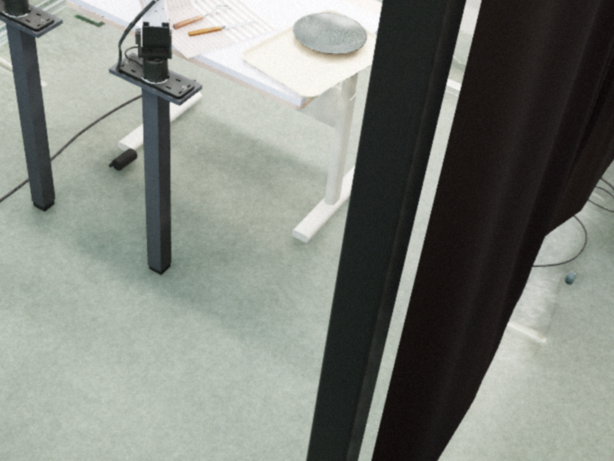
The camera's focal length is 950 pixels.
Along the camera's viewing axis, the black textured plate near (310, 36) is 2.66 m out.
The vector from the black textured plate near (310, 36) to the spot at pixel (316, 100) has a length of 0.35 m.
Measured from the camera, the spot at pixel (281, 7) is 2.78 m away.
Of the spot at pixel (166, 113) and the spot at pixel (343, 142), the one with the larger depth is the spot at pixel (343, 142).
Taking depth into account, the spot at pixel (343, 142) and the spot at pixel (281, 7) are 0.46 m apart.
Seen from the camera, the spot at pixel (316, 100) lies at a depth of 2.98 m.
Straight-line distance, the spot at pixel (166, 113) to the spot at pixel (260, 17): 0.43 m.
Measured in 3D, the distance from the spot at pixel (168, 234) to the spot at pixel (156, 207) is 0.14 m.
